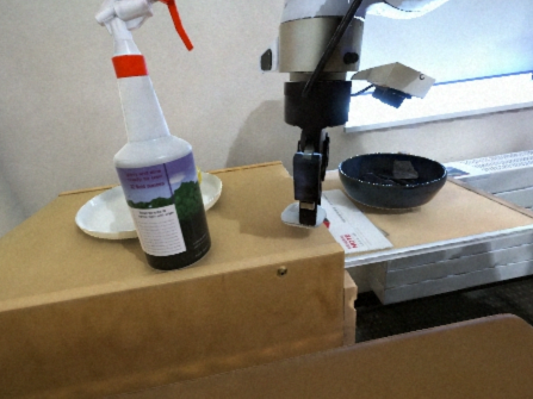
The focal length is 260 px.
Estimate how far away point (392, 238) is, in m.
0.401
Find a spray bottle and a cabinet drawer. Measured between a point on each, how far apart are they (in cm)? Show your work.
Spray bottle: at (159, 184), depth ~ 28.3 cm
Cabinet drawer: at (348, 304), depth ~ 36.7 cm
Gap in the image plane ~ 28.7 cm
Depth gap = 36.7 - 28.3 = 8.4 cm
Total distance = sqrt(gap in the image plane**2 + depth gap**2) = sqrt(28.7**2 + 8.4**2) = 29.9 cm
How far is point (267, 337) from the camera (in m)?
0.365
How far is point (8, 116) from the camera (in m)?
0.653
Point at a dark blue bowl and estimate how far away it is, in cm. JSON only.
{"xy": [433, 178], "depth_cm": 49.7}
